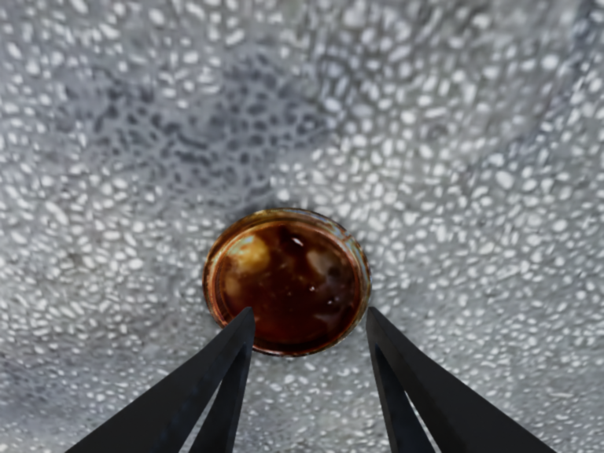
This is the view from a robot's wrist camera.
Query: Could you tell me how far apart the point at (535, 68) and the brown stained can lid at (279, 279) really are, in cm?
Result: Looks like 17.3 cm.
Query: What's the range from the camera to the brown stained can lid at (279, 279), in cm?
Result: That's 13.8 cm.
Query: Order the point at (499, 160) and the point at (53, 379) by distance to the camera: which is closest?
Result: The nearer one is the point at (499, 160).
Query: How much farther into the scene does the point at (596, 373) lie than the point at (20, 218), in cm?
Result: 3.2 cm.
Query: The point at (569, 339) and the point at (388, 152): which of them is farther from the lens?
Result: The point at (569, 339), by depth.
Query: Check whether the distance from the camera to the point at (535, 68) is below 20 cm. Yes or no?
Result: Yes
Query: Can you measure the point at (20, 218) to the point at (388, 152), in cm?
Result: That's roughly 21.8 cm.
